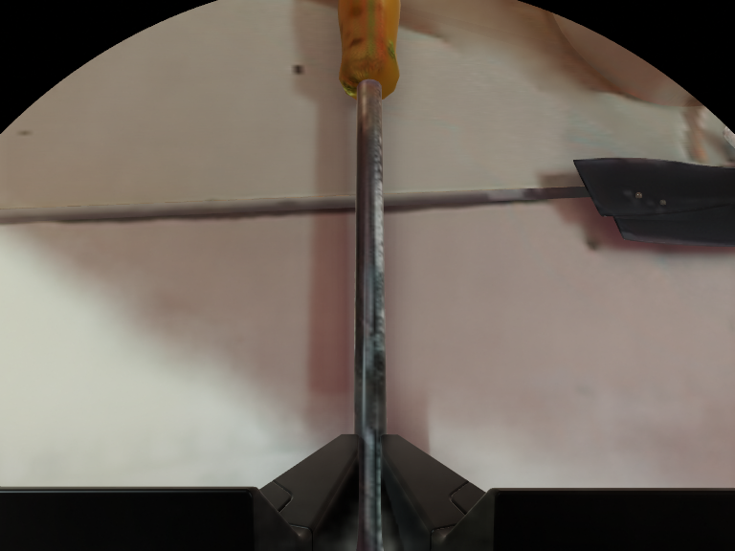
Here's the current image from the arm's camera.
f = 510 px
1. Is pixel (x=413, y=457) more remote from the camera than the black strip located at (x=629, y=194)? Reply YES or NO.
NO
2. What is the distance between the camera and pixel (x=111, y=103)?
I'd estimate 5.9 in.
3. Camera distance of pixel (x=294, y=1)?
The depth is 6.9 in.
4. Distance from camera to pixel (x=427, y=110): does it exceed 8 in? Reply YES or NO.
NO
